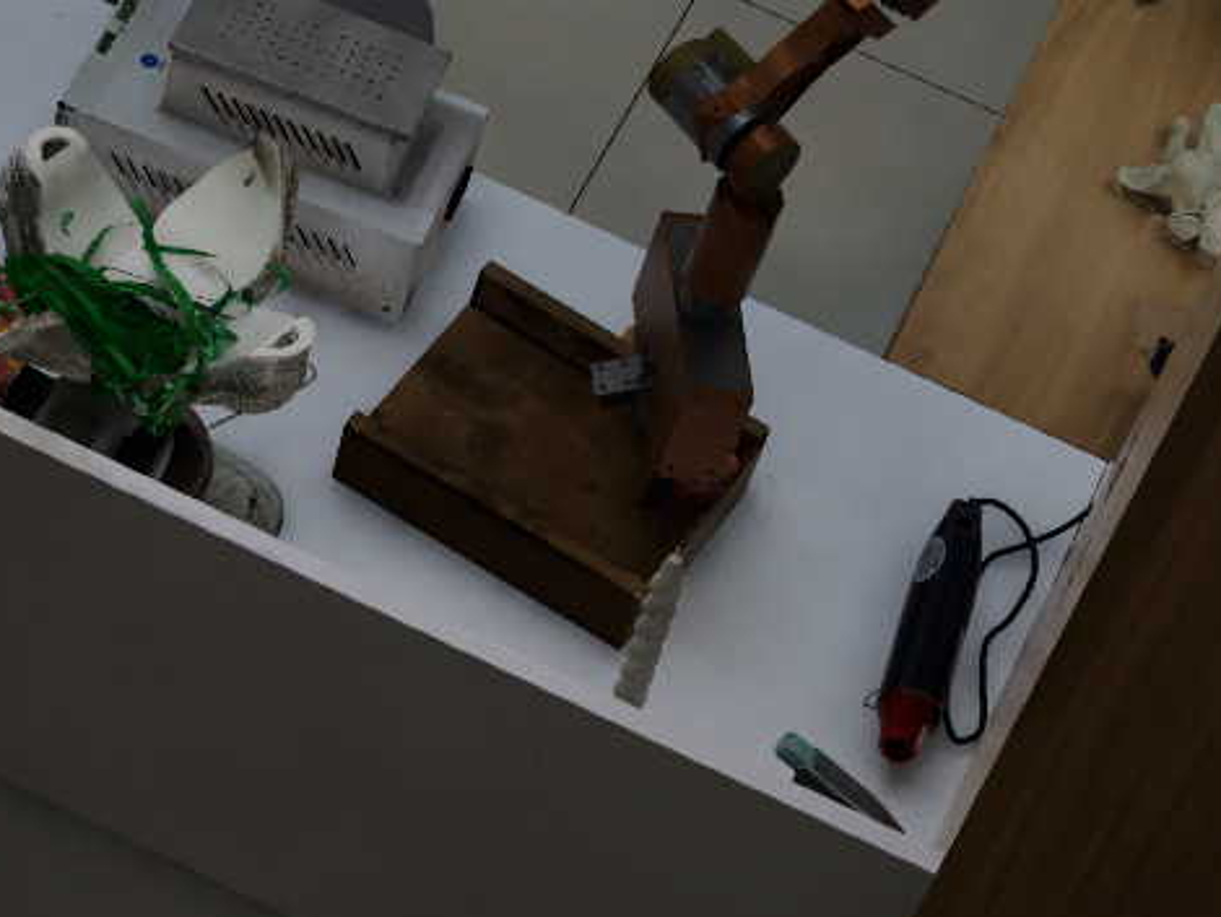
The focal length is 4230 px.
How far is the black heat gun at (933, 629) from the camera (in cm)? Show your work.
True size: about 4.5 cm
Endpoints: (898, 616), (963, 641)
Size in pixels = sqrt((963 - 898)^2 + (641 - 616)^2) = 70 px
Distance = focal length * true size / size in pixels = 4230 * 4.5 / 70 = 271.9 cm
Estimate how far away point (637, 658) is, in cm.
243.4
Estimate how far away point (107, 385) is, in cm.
244.9
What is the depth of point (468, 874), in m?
2.55
